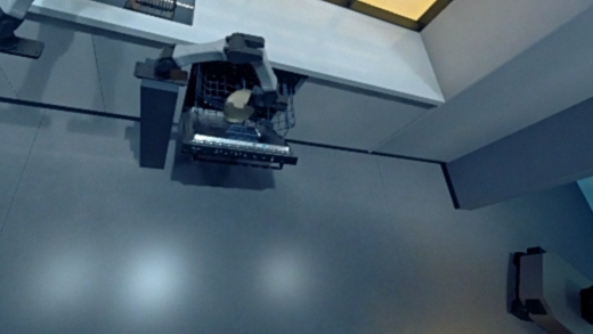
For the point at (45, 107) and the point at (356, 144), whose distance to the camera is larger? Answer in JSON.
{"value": "point at (356, 144)"}

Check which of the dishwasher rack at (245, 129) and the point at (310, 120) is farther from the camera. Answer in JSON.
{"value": "point at (310, 120)"}

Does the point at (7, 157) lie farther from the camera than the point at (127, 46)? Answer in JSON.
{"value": true}

